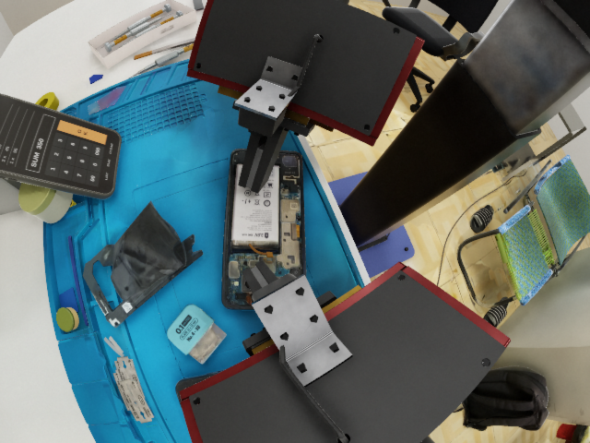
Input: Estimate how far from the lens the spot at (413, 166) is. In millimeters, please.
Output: The spot at (413, 166) sits about 510 mm away.
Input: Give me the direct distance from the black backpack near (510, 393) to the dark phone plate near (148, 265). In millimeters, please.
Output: Straight line: 1303 mm.
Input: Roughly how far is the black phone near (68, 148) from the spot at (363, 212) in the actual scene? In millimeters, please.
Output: Best guess: 739 mm.
